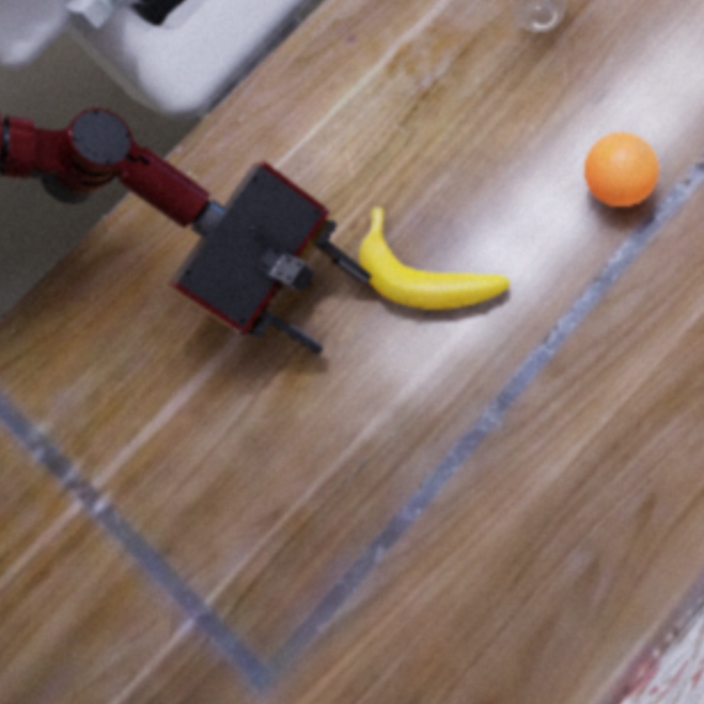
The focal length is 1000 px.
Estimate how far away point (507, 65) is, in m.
1.118
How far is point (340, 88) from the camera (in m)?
1.132
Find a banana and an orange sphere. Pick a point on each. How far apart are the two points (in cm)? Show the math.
Banana: pixel (418, 287), depth ≈ 101.2 cm
Orange sphere: pixel (624, 184), depth ≈ 99.3 cm
Difference in the image plane ≈ 23.0 cm
Depth difference = 101.2 - 99.3 = 1.9 cm
Distance = sqrt(difference in the image plane^2 + depth difference^2) = sqrt(23.0^2 + 1.9^2) = 23.1 cm
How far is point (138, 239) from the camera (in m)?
1.103
